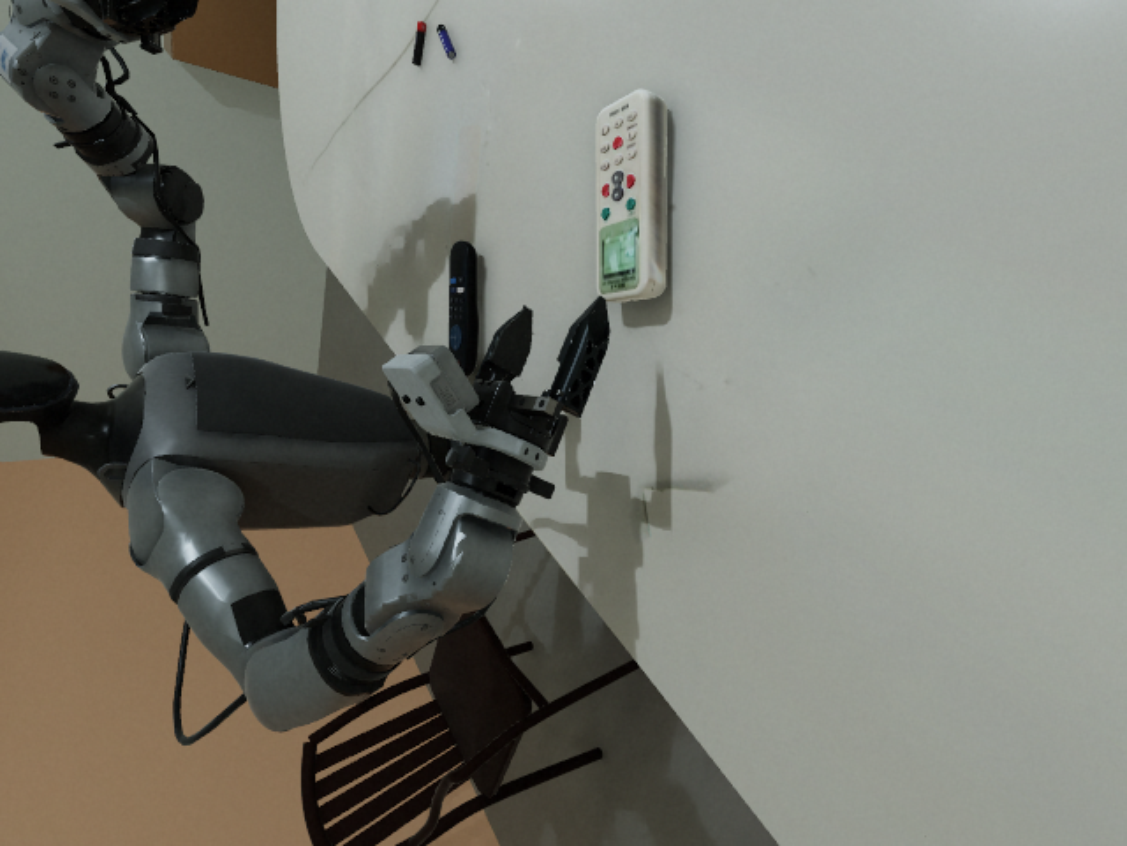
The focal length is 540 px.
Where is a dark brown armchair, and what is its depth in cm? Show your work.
Position in the image: (500, 698)
Edges: (431, 665), (498, 801)
Size in the image = sqrt((498 - 431)**2 + (801 - 665)**2) = 152 px
Actual size ~ 40.7 cm
Distance from the camera = focal length * actual size / size in the image = 540 * 40.7 / 152 = 144.6 cm
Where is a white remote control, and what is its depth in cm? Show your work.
Position in the image: (631, 185)
Edges: (631, 93), (631, 301)
Size in the image = 301 - 93 = 208 px
Actual size ~ 13.2 cm
Distance from the camera = focal length * actual size / size in the image = 540 * 13.2 / 208 = 34.3 cm
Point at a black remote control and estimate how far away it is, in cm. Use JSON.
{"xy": [467, 342], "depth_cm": 55.9}
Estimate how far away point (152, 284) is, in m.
0.63
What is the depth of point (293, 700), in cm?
37.4
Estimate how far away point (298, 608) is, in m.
0.41
